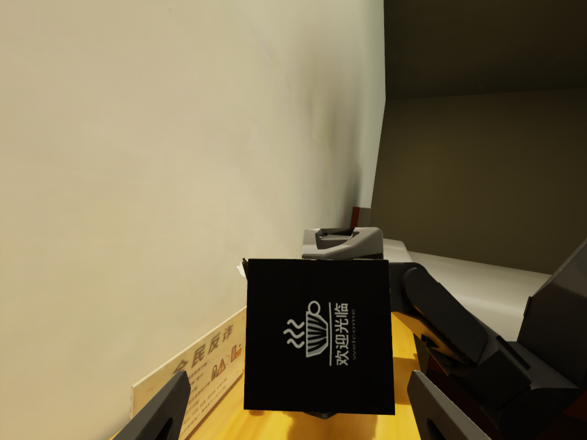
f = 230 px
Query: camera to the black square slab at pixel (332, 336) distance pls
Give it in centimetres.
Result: around 12.2 cm
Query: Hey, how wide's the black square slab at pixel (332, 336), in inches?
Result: around 3.1 in
